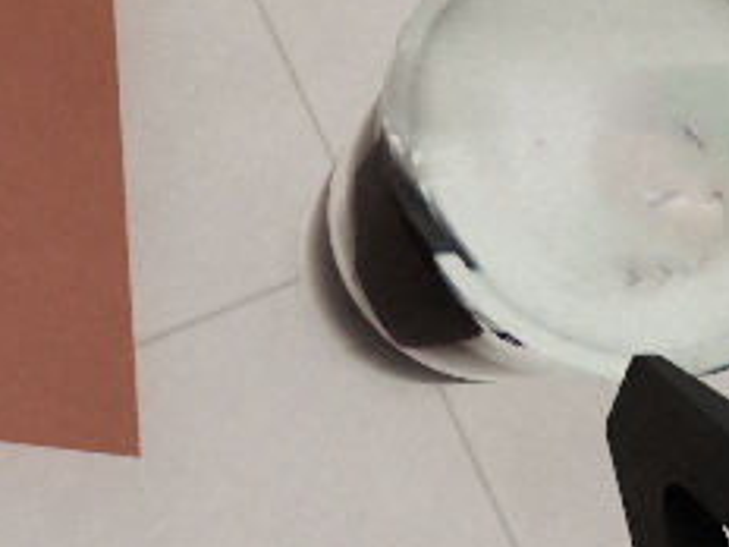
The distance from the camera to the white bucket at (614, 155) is 69.3 centimetres.
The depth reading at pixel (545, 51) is 69.5 centimetres.
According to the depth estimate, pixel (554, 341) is 63.9 centimetres from the camera.
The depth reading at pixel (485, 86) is 67.6 centimetres.
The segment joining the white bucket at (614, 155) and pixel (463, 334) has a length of 16.4 centimetres.
